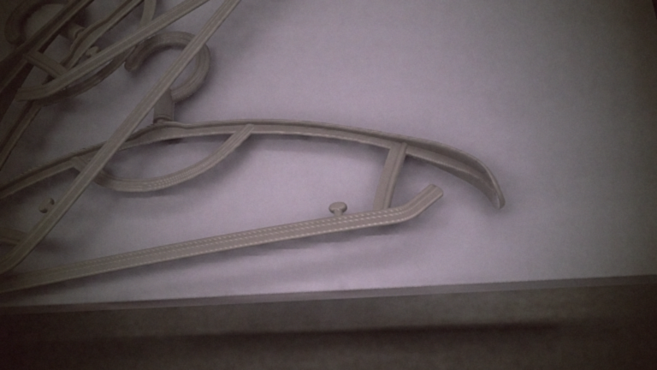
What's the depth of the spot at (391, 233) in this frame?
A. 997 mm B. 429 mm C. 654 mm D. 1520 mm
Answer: B
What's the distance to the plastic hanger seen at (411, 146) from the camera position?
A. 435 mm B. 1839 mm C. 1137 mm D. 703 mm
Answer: A
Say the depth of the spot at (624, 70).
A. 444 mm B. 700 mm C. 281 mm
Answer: A
